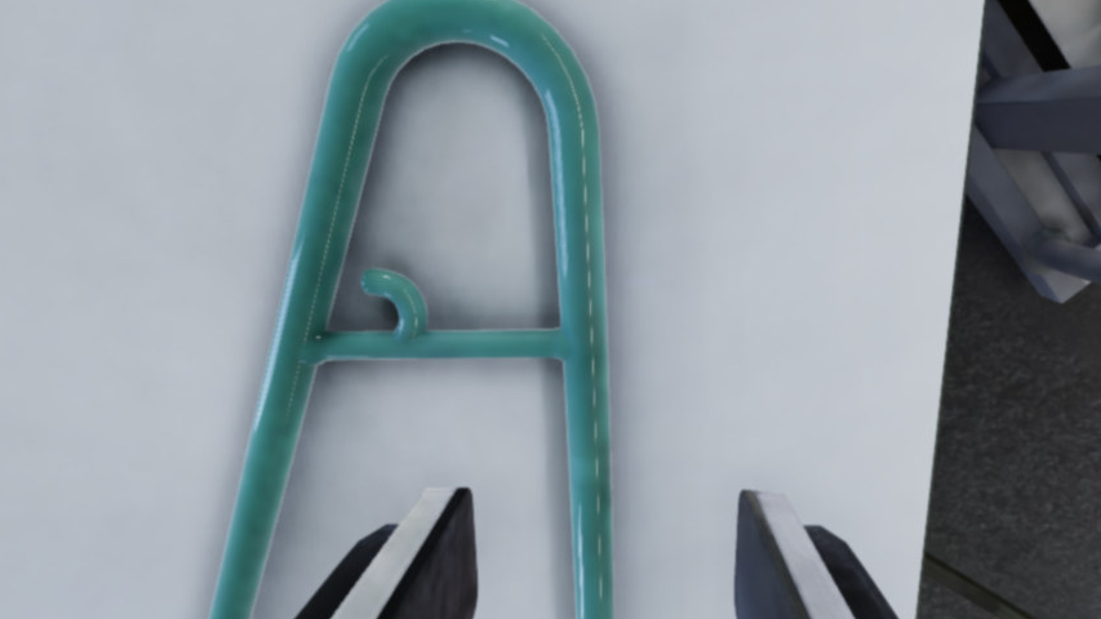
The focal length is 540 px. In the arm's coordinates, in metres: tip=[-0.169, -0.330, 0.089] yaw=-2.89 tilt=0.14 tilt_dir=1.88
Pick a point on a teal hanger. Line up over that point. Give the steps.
Teal hanger: at (324, 255)
Going straight down, the gripper lands at: (606, 452)
Gap right in the picture ~ -0.050 m
Gap up in the picture ~ 0.042 m
Picture right, in the arm's axes = (cos(yaw), sin(yaw)) = (cos(-2.89), sin(-2.89)) = (-0.969, -0.249)
Picture up, in the arm's axes = (-sin(yaw), cos(yaw)) = (0.249, -0.969)
Move = gap right * picture right + gap up * picture up = -0.050 * (-0.969, -0.249) + 0.042 * (0.249, -0.969) = (0.059, -0.028) m
Goal = tip + move = (-0.169, -0.330) + (0.059, -0.028) = (-0.110, -0.358) m
Length of the move = sqrt(0.059**2 + (-0.028)**2) = 0.065 m
Lined up already (within 0.02 m)? 0.065 >= 0.02, so no
